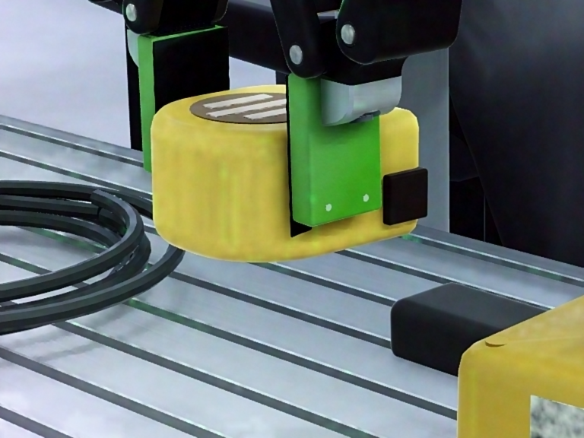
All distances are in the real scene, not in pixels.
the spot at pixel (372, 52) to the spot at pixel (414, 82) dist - 675 mm.
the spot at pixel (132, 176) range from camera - 860 mm.
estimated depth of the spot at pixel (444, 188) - 1180 mm.
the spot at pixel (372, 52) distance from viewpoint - 474 mm.
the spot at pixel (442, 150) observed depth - 1172 mm.
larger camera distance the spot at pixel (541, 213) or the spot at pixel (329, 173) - The spot at pixel (541, 213).
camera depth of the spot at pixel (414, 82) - 1145 mm.
